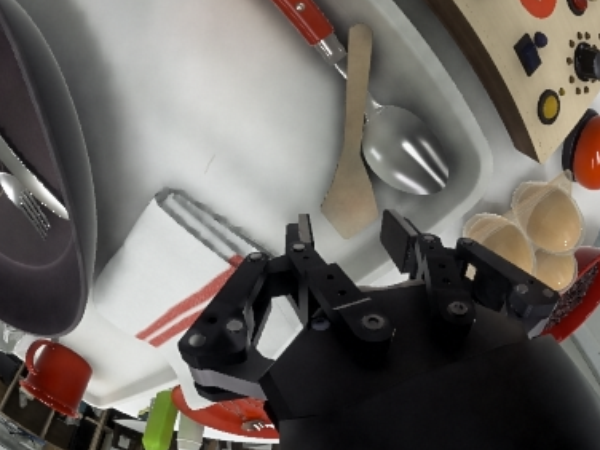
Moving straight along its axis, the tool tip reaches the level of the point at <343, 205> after 0.9 centimeters.
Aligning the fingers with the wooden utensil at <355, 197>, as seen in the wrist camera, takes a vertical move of 1.5 centimeters up.
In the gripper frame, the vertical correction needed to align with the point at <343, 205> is 0.9 centimeters up.
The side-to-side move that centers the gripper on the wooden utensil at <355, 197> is 0.7 centimeters right.
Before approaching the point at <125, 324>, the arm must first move 17.2 centimeters left and 10.5 centimeters down.
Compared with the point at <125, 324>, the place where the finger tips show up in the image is higher.
